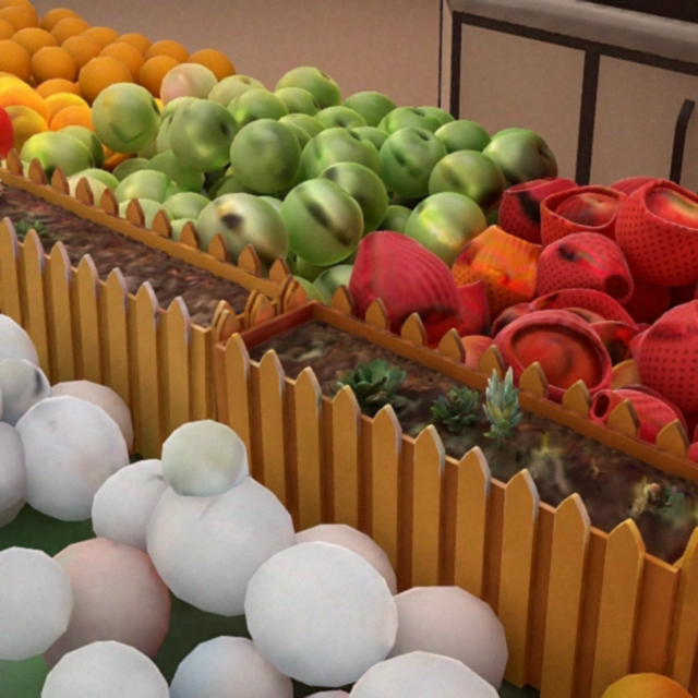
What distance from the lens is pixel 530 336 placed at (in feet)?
2.976

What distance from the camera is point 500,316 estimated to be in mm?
1138

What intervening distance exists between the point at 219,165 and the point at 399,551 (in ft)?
2.002

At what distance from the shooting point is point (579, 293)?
107.0 centimetres

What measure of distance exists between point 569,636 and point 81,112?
103.8 centimetres

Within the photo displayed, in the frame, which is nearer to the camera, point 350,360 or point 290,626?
point 290,626

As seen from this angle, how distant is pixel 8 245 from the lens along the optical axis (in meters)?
1.088

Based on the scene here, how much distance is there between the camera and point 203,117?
1.329m

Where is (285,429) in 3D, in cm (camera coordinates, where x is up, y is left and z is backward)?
(-5.7, 4.5, -91.0)

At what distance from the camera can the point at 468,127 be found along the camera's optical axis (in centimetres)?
139.4

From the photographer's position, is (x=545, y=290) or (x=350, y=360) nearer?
(x=350, y=360)

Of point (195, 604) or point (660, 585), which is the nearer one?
point (660, 585)

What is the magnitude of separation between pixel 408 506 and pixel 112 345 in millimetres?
312

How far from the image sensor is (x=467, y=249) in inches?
46.04

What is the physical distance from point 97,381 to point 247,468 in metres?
0.290

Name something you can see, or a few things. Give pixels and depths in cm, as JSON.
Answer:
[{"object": "green apple", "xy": [322, 232], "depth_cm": 113.2}]

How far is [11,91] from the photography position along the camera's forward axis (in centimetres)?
157.0

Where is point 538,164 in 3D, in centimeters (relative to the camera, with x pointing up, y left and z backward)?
(19.3, -19.7, -133.2)
